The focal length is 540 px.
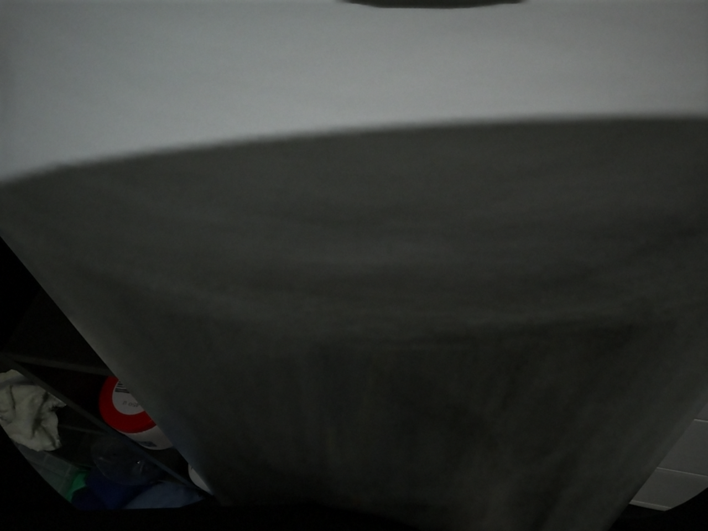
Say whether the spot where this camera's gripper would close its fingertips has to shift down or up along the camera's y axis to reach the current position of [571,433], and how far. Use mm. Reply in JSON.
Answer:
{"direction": "up", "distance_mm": 54}

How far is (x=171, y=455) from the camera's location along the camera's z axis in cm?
85.1

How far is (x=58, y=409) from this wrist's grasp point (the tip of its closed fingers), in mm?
741

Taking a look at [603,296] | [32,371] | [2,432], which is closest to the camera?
[603,296]

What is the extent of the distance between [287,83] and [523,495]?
2.8 cm

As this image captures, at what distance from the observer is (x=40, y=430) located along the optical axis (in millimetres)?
734

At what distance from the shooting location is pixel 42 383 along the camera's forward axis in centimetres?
57.9

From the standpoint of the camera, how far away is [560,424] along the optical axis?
0.088 ft

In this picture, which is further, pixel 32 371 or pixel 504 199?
pixel 32 371

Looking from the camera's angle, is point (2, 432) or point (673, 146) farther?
point (2, 432)

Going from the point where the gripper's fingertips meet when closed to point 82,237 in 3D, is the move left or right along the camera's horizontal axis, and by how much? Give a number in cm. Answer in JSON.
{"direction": "left", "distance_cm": 1.9}

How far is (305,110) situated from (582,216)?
1.2 cm

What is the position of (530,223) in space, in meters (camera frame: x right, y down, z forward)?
(0.007, -0.002, 0.020)

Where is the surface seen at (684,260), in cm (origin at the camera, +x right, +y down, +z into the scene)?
(1.2, 0.0, 2.0)

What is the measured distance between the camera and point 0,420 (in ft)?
2.40

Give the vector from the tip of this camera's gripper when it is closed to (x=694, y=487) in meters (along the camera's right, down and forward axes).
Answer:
(0.189, 0.064, 0.157)

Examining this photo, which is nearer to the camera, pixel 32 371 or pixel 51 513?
pixel 51 513

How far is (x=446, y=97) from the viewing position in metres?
0.02

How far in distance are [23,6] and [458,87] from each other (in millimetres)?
26

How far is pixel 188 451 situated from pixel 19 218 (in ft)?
0.09

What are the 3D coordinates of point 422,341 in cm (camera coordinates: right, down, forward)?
(0.3, 0.3, 2.1)

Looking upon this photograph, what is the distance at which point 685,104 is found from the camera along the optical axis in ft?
0.07

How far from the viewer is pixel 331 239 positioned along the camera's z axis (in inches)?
0.83

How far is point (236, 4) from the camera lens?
0.03 metres

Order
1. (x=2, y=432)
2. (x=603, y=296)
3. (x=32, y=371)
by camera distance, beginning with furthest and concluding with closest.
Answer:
(x=32, y=371) > (x=2, y=432) > (x=603, y=296)
